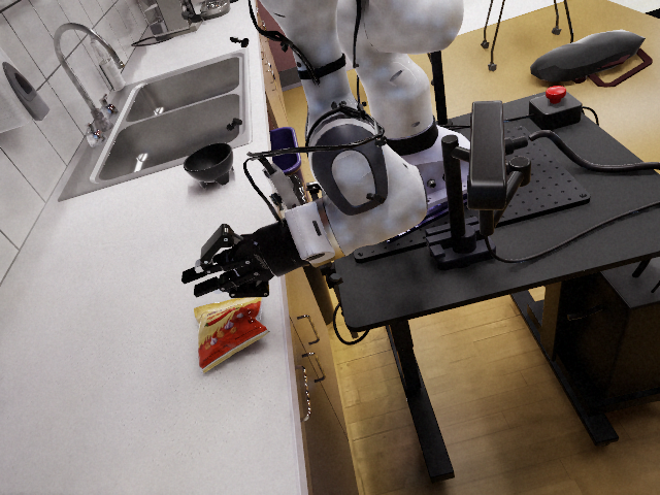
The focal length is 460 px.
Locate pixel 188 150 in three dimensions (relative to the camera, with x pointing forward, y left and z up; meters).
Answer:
(1.579, 0.487, 0.335)

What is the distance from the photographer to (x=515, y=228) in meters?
0.861

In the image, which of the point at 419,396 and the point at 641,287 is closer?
the point at 641,287

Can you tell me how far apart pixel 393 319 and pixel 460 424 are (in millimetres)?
818

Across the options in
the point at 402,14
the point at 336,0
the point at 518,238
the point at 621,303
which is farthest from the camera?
the point at 621,303

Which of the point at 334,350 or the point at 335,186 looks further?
the point at 334,350

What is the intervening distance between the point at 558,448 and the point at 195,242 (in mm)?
1143

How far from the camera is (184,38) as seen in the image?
2.215 meters

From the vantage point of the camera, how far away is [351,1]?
71.5 cm

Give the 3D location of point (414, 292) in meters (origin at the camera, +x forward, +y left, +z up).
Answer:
(0.808, -0.148, -0.079)

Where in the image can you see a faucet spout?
[72,25]

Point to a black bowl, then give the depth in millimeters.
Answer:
(217, 167), 1042 millimeters

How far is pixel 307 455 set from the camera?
2.493ft

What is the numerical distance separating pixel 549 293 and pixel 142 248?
3.507 feet

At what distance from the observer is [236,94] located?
1.515 m

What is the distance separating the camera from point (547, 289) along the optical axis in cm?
129.8

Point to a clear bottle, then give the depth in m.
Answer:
(101, 53), 1.750 m

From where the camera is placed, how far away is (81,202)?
120.5 centimetres

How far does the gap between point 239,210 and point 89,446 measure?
20.42 inches

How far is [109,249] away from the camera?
3.306ft

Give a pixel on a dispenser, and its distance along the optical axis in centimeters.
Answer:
[20,81], 110.3 centimeters
